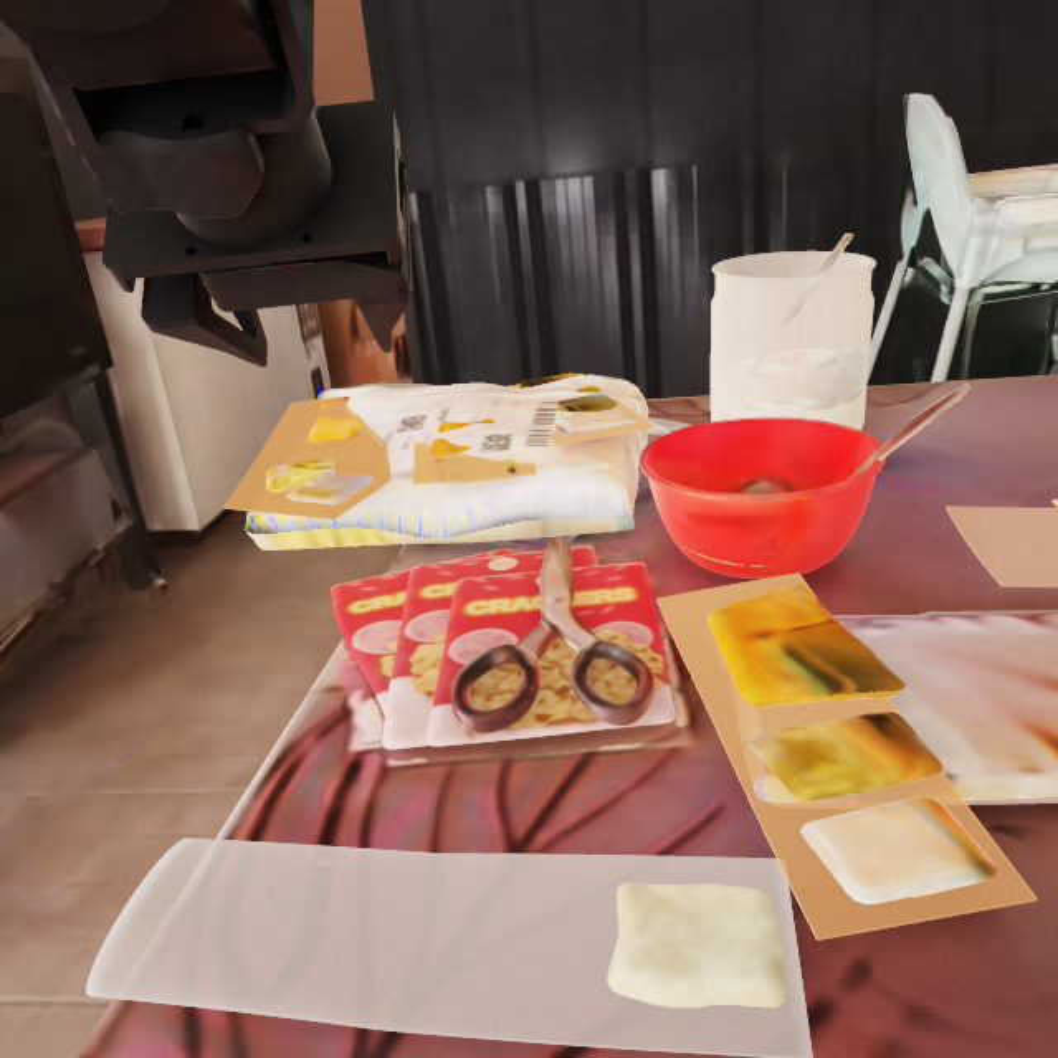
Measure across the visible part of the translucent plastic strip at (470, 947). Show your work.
True size ≈ 16.8 cm
Edge pixels: (107, 934), (798, 959)
Size in the image = √((798 − 107)² + (959 − 934)²) = 691 px
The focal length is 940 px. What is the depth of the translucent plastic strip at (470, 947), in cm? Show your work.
Depth = focal length × true size / size in the image = 940 × 16.8 / 691 = 22.9 cm
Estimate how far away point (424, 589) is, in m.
0.421
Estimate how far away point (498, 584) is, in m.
0.413
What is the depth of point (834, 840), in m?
0.235
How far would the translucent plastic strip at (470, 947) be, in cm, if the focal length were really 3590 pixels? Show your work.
Depth = focal length × true size / size in the image = 3590 × 16.8 / 691 = 87.3 cm
